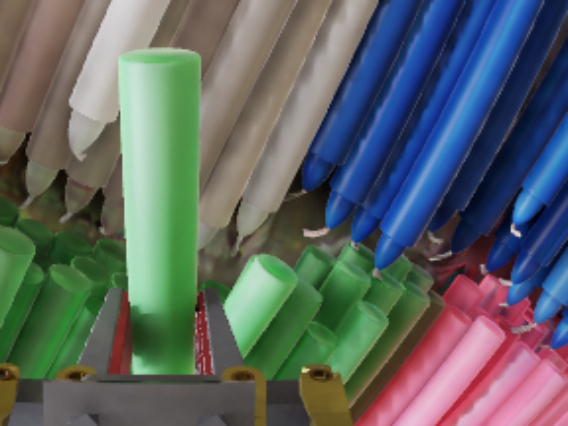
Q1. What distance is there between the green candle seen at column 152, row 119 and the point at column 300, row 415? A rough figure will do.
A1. 9 cm.

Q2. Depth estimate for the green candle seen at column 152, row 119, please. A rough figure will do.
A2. 15 cm.

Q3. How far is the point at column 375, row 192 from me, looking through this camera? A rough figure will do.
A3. 32 cm.

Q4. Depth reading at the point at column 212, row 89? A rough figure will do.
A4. 26 cm.

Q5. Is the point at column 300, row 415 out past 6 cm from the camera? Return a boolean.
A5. True

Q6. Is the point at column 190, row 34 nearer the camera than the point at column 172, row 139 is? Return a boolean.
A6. False

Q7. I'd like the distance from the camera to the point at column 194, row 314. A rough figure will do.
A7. 19 cm.

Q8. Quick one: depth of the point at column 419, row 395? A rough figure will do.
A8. 37 cm.

